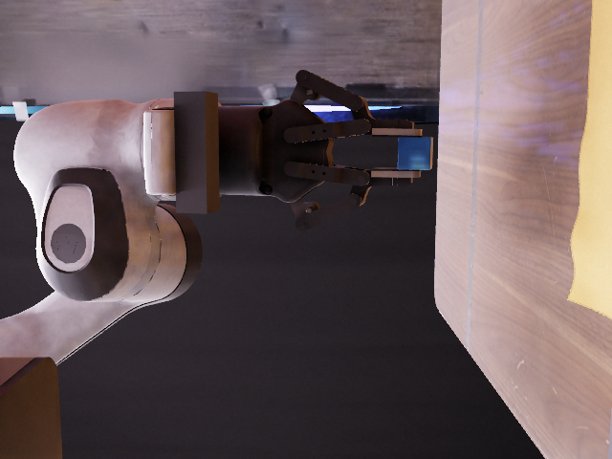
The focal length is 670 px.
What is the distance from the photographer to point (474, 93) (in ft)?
2.514

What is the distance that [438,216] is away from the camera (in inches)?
38.52

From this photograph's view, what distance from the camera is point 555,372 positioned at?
52.1cm

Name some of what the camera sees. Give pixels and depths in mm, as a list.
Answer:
- blue block (417,151): 520 mm

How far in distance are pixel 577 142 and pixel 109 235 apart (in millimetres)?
363

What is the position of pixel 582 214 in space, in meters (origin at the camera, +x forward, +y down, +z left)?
(0.458, -0.010, -0.189)

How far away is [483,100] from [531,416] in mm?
337

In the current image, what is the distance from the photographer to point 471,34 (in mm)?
779

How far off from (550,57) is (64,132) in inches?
15.78

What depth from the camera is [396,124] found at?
527mm

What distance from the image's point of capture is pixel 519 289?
0.606 meters

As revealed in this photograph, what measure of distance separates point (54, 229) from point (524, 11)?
44.4cm

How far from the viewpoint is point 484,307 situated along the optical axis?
727mm

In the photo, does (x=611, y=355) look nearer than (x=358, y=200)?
Yes

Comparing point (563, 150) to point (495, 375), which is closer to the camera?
point (563, 150)

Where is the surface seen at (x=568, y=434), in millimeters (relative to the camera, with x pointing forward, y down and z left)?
(494, 151, -193)

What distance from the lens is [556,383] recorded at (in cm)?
51.9
